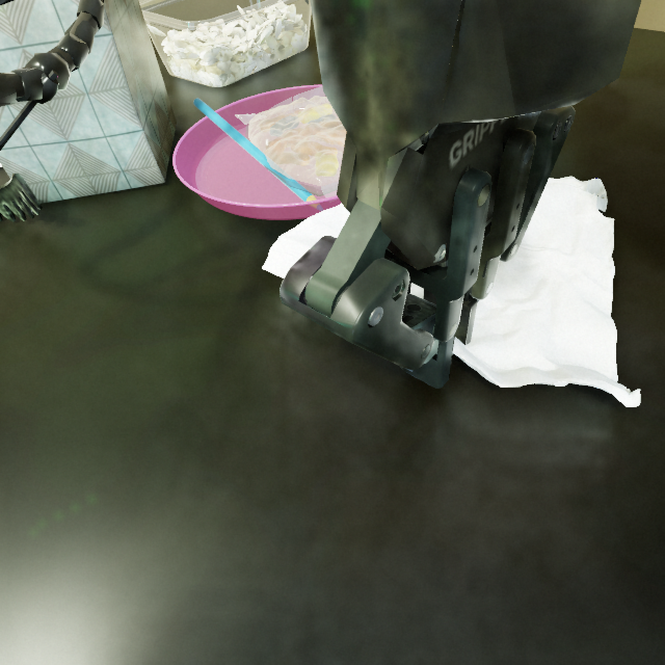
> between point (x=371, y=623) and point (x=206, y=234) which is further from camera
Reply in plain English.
Of the pair point (x=371, y=623) and point (x=206, y=234), the one farther out is point (x=206, y=234).
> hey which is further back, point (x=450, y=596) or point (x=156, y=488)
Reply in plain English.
As for point (x=450, y=596) and point (x=156, y=488), the farther away is point (x=156, y=488).
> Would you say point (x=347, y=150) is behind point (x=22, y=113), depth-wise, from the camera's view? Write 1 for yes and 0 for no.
0
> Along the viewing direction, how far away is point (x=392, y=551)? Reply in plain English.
The camera sees point (x=392, y=551) at a depth of 16.9 centimetres.
